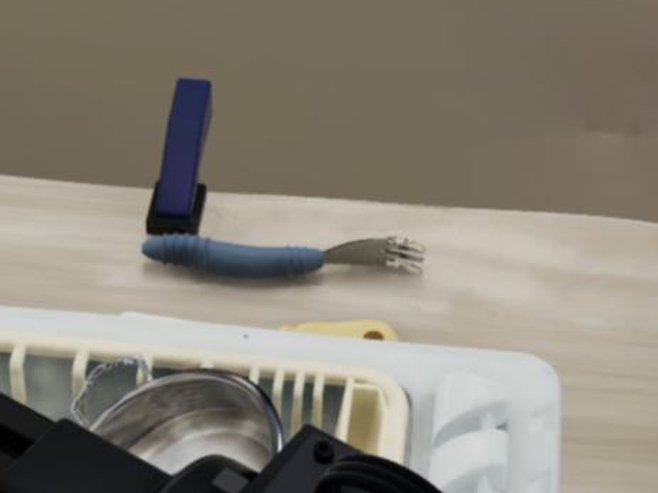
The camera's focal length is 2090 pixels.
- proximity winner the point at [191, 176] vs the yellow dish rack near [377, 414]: The yellow dish rack near [377, 414]
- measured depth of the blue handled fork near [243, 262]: 99 cm
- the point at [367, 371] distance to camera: 85 cm
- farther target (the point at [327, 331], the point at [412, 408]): The point at [327, 331]
